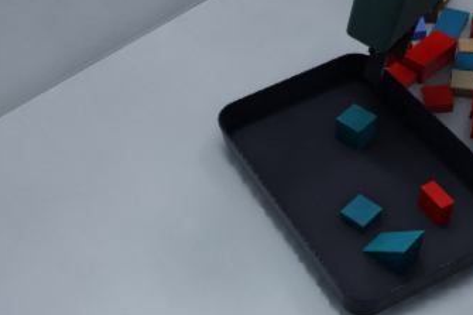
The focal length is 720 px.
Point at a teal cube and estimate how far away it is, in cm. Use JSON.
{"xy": [362, 130], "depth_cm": 72.7}
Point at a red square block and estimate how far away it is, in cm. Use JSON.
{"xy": [432, 95], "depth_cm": 76.8}
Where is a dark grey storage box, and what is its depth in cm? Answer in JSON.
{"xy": [312, 161], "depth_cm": 74.5}
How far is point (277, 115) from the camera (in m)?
0.79
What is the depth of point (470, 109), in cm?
75.6
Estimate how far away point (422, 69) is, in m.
0.78
